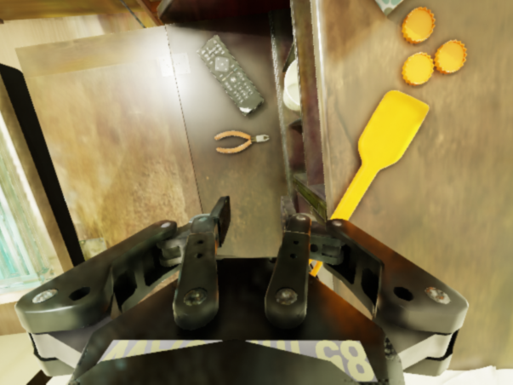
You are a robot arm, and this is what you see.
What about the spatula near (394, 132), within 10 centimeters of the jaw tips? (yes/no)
no
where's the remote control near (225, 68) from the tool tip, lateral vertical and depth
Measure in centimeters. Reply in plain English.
Move the gripper 7.3 centimeters to the left, 17.7 centimeters up and 32.1 centimeters forward.
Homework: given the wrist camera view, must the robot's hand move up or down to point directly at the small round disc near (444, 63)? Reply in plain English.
The answer is up.
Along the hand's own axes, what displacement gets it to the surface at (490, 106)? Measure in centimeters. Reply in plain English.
Move the gripper 27.4 centimeters to the right, 8.4 centimeters up and 10.2 centimeters forward.
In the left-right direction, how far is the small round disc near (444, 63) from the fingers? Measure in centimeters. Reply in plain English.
Maybe 20.5 centimeters to the right.
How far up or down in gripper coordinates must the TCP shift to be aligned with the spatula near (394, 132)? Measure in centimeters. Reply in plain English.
In the gripper's frame, the vertical correction needed to align with the spatula near (394, 132) is 5.5 centimeters up.
